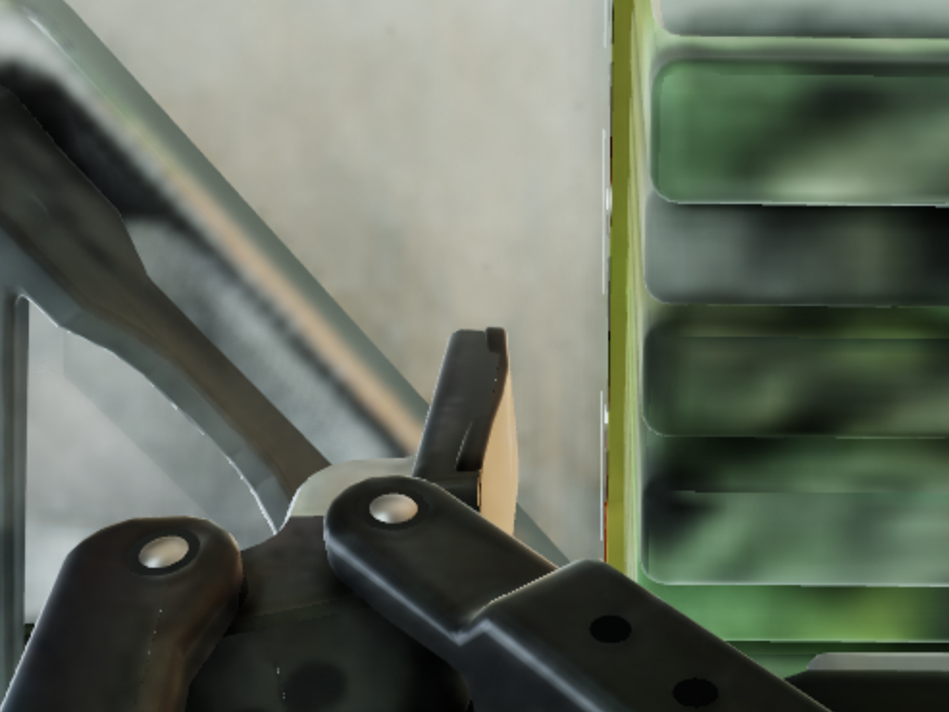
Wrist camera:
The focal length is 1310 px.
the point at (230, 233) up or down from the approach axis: Down
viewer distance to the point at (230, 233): 0.25 m
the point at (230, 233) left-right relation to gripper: Left
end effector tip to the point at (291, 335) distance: 0.12 m
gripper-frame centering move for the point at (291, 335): Left by 0.09 m, down by 0.03 m
